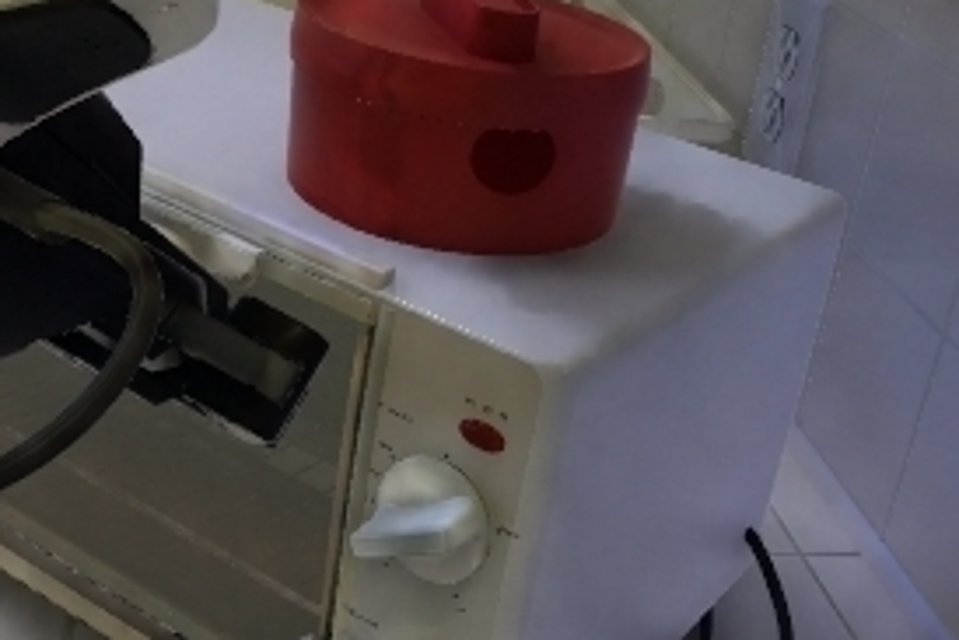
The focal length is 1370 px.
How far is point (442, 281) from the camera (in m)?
0.407
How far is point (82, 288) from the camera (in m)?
0.276
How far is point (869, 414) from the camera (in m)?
0.697
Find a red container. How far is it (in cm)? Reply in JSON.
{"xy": [526, 110], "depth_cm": 40.9}
